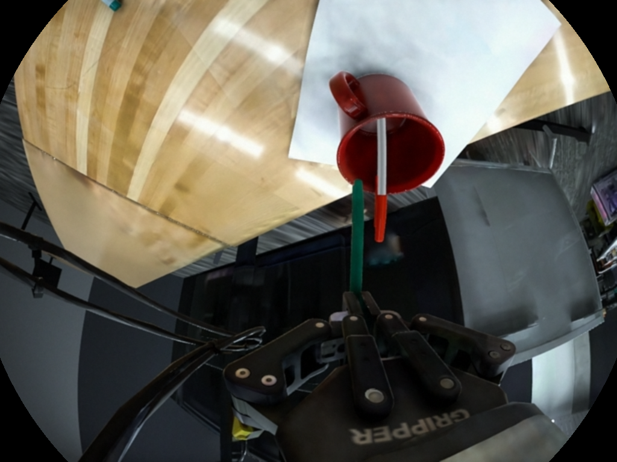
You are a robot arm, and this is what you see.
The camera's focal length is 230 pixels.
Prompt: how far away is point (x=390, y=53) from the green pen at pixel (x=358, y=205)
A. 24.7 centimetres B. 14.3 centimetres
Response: B. 14.3 centimetres

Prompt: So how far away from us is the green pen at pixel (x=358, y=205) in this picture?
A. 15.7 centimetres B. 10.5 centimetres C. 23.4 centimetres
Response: A. 15.7 centimetres

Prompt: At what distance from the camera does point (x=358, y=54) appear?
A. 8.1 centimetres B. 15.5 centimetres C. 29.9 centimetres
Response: B. 15.5 centimetres

